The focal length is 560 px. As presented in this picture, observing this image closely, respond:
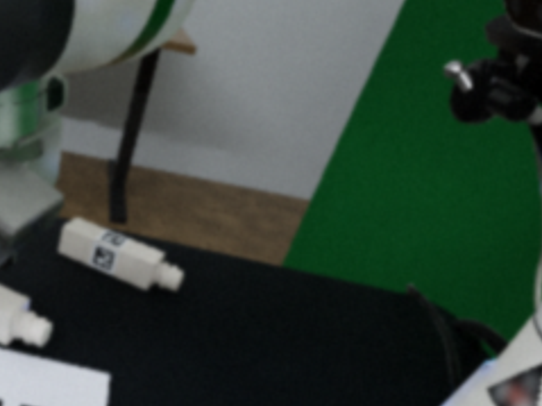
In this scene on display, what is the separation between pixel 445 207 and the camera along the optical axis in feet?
4.412

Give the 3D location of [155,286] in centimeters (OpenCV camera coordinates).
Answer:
(-11.4, 8.2, 54.1)

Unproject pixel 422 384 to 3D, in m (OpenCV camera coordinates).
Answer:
(0.121, 0.166, 0.563)

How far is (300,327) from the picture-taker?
0.573m

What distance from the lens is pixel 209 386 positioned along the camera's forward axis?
0.438 m

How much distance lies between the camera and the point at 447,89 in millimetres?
1411

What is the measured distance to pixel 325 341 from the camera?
567mm

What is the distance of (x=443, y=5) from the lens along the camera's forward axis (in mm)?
1442

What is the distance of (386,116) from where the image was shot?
1523 mm

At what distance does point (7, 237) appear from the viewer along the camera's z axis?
0.290 meters

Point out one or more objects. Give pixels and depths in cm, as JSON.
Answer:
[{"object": "white block", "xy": [3, 323], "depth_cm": 37.3}]
